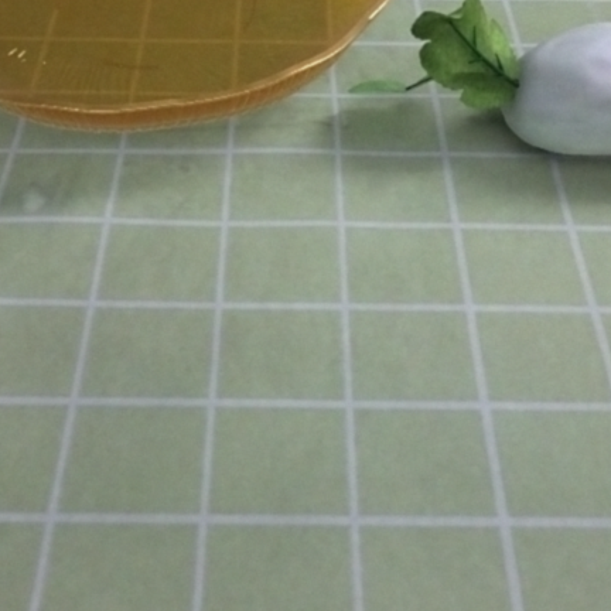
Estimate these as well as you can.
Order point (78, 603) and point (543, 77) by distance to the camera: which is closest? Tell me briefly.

Pretty sure it's point (78, 603).

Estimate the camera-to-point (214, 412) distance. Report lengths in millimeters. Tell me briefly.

I'd say 216 mm.

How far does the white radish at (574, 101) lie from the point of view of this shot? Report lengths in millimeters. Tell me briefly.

That's 246 mm.

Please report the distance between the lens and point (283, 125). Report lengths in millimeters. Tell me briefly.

Estimated at 287 mm.

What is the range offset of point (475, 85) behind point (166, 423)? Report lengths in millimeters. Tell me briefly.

Point (475, 85) is 39 mm farther back.

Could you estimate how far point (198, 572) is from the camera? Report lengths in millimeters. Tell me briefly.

I'd estimate 189 mm.

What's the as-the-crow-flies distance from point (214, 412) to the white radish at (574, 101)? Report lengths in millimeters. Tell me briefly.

roughly 179 mm

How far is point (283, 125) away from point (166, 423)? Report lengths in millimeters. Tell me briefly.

~147 mm

